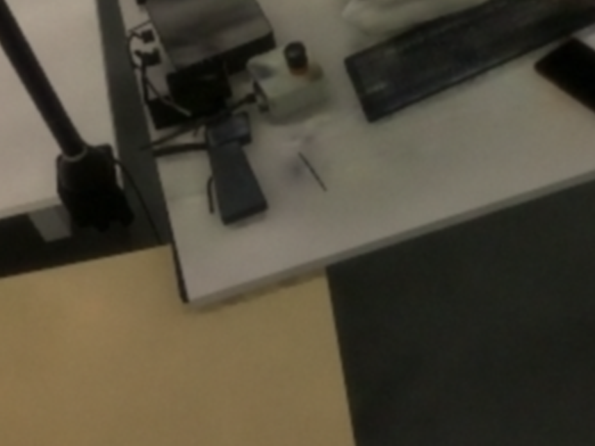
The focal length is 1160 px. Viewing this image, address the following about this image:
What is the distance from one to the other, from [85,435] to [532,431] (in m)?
0.932

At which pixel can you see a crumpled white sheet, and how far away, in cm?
(416,10), 160.1 cm

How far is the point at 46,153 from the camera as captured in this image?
1548 millimetres

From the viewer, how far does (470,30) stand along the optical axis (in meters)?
1.581

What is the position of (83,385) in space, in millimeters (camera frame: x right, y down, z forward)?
(-262, 199, 1442)

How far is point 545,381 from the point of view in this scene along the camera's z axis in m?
2.091

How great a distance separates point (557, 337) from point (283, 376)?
0.872m

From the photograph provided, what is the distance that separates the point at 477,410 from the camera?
2.082 metres

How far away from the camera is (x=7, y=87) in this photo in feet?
5.290

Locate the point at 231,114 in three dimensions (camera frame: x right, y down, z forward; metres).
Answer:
(-0.088, -0.146, 1.558)

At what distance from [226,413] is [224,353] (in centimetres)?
7.6

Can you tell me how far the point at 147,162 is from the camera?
8.024 ft

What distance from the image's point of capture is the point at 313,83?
1534 millimetres

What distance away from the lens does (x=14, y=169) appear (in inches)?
60.73

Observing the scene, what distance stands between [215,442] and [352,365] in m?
0.801
